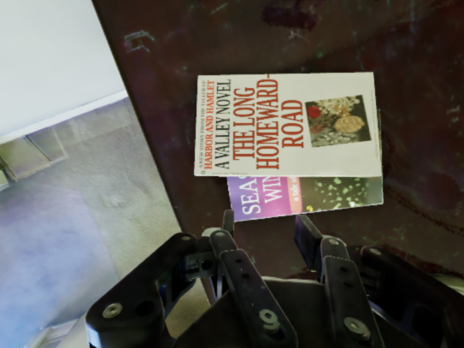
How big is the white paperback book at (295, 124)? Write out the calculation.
True size ≈ 17.7 cm
Opposite edges: (196, 124), (377, 124)
Apparent size = 377 - 196 = 181 px
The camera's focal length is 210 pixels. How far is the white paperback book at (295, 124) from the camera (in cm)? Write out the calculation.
Depth = focal length · true size / apparent size = 210 · 17.7 / 181 = 20.5 cm
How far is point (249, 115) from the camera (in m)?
0.211
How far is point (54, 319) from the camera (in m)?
1.215
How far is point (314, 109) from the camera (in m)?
0.208
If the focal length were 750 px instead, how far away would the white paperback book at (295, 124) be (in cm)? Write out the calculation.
Depth = focal length · true size / apparent size = 750 · 17.7 / 181 = 73.3 cm
